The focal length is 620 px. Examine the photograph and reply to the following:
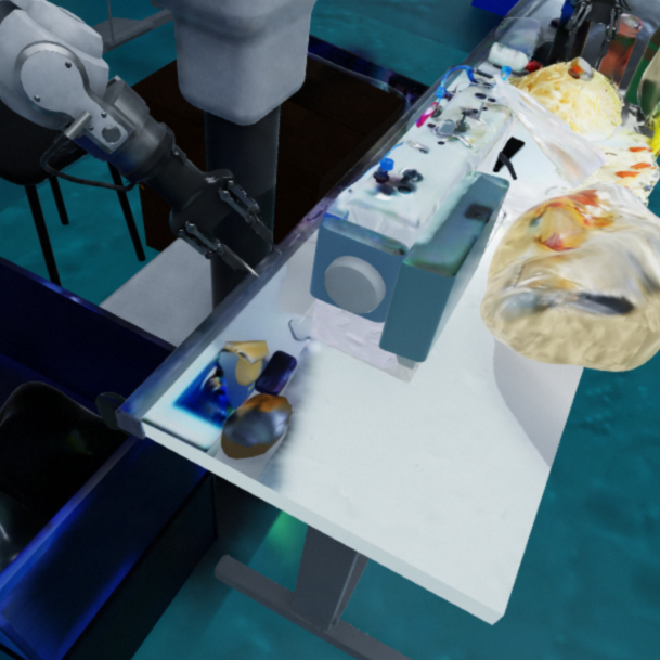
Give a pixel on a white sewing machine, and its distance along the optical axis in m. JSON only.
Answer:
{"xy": [419, 198], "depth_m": 0.739}

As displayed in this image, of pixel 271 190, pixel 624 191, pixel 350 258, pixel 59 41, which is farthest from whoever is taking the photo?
pixel 271 190

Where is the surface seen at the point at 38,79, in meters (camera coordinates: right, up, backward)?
(-0.241, 0.207, -0.537)

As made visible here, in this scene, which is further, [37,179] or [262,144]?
[37,179]

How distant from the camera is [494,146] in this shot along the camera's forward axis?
886 mm

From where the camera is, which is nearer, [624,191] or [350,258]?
[350,258]

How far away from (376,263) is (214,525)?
2.834 feet

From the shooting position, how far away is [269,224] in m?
1.26

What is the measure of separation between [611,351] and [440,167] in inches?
12.64

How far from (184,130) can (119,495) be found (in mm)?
1054

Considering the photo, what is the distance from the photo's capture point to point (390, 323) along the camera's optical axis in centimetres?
74.2

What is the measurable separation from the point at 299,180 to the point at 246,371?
0.86 m

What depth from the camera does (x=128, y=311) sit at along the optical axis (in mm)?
1455

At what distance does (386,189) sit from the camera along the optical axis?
0.74 m

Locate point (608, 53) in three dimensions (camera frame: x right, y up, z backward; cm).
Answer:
(65.5, 64.8, -147.6)

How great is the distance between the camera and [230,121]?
41.84 inches

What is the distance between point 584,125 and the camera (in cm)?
135.1

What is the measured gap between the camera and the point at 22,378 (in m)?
1.23
